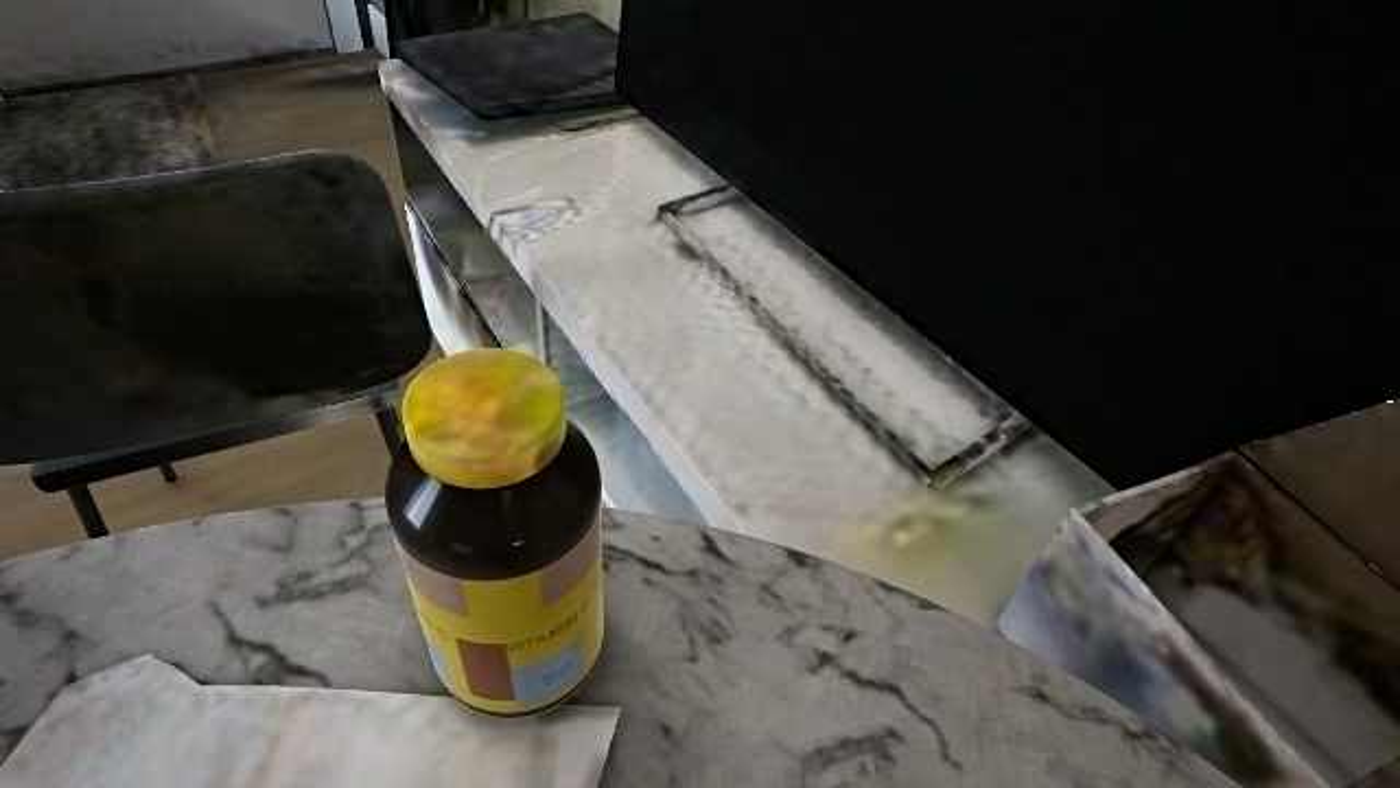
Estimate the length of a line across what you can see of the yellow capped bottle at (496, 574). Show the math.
True size ≈ 7.3 cm
Edge pixels: (409, 585), (601, 561)
Apparent size = √((601 − 409)² + (585 − 561)²) = 193 px
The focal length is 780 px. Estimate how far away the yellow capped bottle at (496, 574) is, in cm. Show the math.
Depth = focal length × true size / apparent size = 780 × 7.3 / 193 = 29.5 cm
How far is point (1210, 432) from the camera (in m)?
0.542
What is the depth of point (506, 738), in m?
0.346
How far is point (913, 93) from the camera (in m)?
0.671
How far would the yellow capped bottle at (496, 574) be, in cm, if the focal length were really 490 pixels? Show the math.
Depth = focal length × true size / apparent size = 490 × 7.3 / 193 = 18.5 cm
